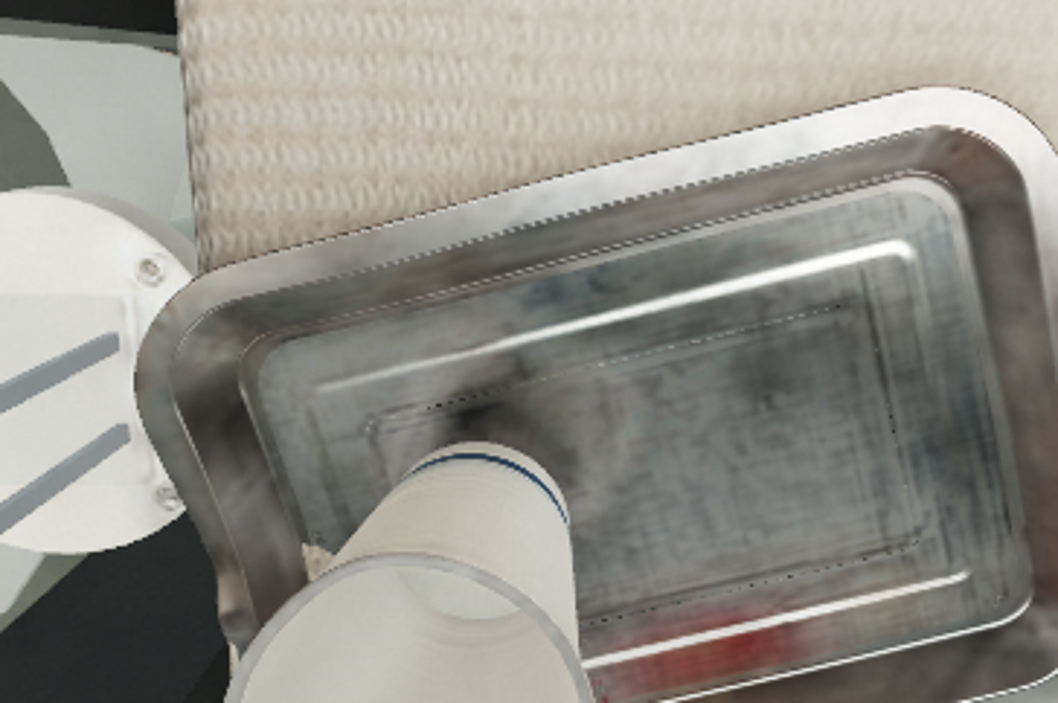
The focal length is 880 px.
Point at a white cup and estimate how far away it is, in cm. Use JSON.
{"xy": [449, 588], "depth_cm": 25.7}
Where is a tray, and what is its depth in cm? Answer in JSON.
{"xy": [792, 480], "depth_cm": 25.9}
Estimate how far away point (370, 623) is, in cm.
23.6
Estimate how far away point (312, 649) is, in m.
0.210
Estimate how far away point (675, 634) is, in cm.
26.8
